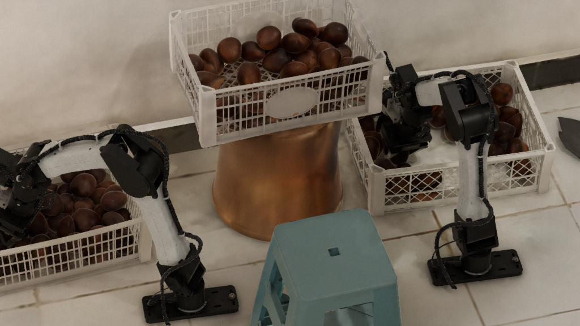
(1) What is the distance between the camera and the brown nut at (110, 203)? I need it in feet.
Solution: 14.8 ft.
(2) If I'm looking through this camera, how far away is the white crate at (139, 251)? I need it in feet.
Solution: Around 14.7 ft.
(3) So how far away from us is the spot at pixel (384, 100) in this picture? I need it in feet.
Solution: About 15.4 ft from the camera.
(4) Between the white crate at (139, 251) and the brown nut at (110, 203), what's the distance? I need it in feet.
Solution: ~0.4 ft
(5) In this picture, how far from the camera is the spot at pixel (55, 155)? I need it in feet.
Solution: Around 13.8 ft.
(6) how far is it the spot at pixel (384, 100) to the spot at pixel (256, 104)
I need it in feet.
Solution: Around 1.6 ft, point to point.
